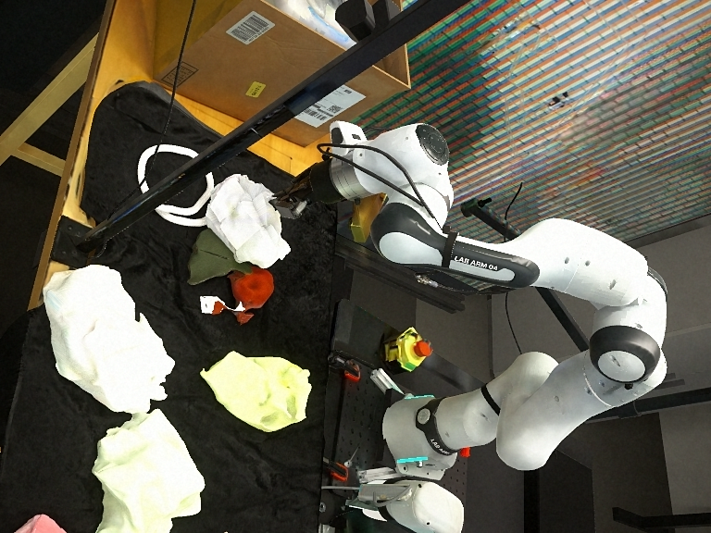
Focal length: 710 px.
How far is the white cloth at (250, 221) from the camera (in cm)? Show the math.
Real size: about 19.0 cm
Opposite edges: (219, 183), (281, 259)
Size in the image = sqrt((281 - 219)^2 + (259 - 183)^2) = 98 px
Depth = focal length * real size / size in the image = 710 * 19.0 / 98 = 137.7 cm
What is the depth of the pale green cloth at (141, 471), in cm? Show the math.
Real size: about 14.5 cm
Opposite edges: (95, 475), (196, 468)
Size in the image = sqrt((196 - 95)^2 + (475 - 468)^2) = 101 px
Depth = focal length * real size / size in the image = 710 * 14.5 / 101 = 101.9 cm
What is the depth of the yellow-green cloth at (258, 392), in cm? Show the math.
Real size: about 17.5 cm
Opposite edges: (209, 385), (307, 399)
Size in the image = sqrt((307 - 209)^2 + (399 - 385)^2) = 99 px
Depth = focal length * real size / size in the image = 710 * 17.5 / 99 = 125.5 cm
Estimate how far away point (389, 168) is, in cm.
108.0
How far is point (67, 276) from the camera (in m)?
1.088
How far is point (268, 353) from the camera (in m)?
1.361
